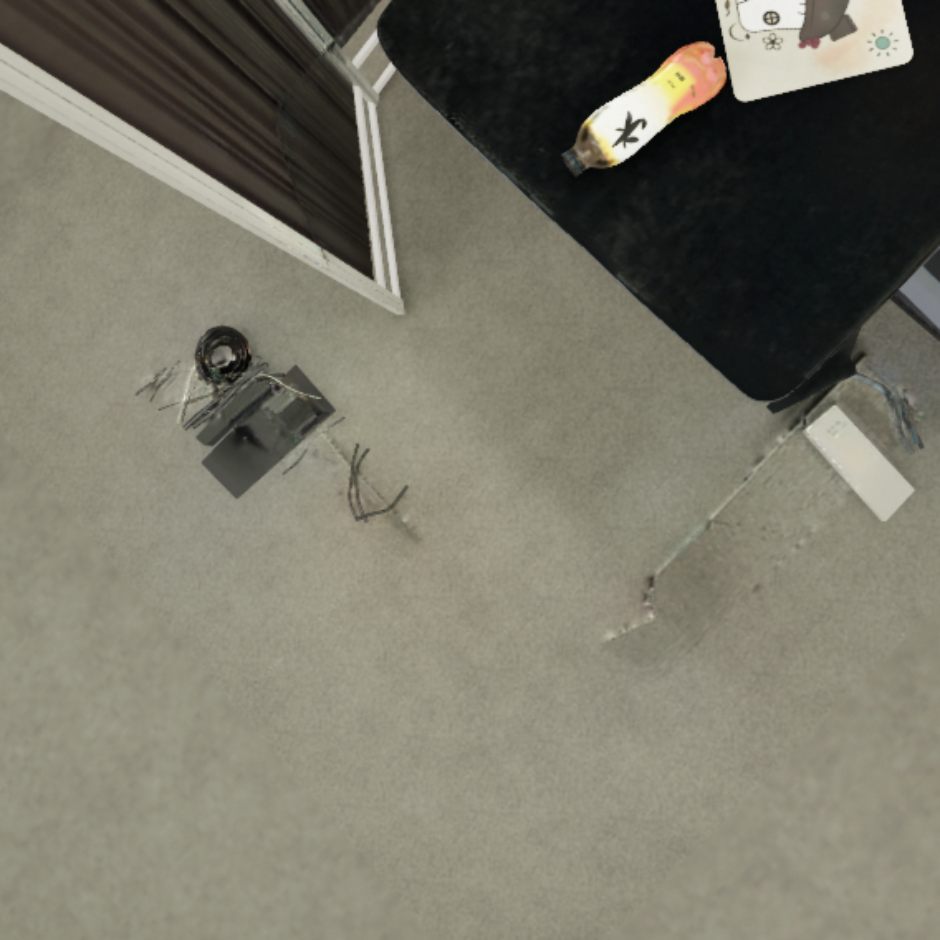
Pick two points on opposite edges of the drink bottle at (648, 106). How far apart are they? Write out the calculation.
Physical size ≈ 19.5 cm
Edge pixels: (575, 159), (717, 57)
Size in pixels = sqrt((717 - 575)^2 + (159 - 57)^2) = 175 px
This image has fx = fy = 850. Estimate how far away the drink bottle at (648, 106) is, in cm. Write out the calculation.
Distance from the camera = focal length * physical size / size in pixels = 850 * 19.5 / 175 = 94.7 cm
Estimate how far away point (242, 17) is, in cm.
131.9
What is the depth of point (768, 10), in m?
1.018
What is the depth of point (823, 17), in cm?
100.7
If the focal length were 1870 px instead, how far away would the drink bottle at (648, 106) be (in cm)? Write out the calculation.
Distance from the camera = focal length * physical size / size in pixels = 1870 * 19.5 / 175 = 208.4 cm
